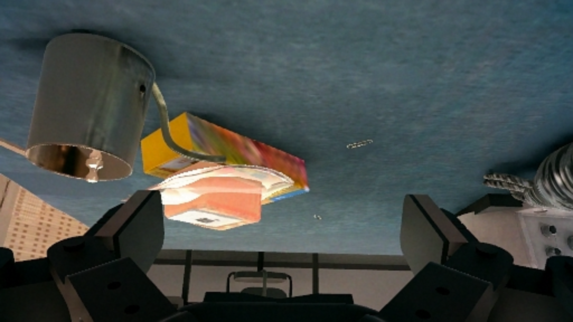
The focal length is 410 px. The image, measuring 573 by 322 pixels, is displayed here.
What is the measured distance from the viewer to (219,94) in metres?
0.34

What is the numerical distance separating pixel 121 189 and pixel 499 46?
498 millimetres

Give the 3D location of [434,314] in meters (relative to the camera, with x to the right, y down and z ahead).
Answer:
(0.025, 0.026, 0.071)

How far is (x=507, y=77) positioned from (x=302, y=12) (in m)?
0.17

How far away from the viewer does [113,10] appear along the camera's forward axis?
251mm

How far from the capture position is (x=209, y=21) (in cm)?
25.9

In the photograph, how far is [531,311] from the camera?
95 millimetres

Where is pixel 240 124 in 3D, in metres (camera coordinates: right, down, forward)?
(-0.044, -0.034, 0.389)

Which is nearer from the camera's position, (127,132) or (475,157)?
(127,132)

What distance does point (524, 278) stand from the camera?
9.9 centimetres

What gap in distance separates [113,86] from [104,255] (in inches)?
7.71

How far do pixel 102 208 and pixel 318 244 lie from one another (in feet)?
1.52

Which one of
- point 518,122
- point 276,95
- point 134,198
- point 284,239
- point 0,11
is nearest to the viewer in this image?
point 134,198

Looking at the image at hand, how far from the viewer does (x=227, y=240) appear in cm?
91.0

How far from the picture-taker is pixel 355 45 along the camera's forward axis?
0.28 metres

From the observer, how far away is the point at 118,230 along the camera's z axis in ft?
0.36

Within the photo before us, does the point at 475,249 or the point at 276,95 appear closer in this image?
the point at 475,249
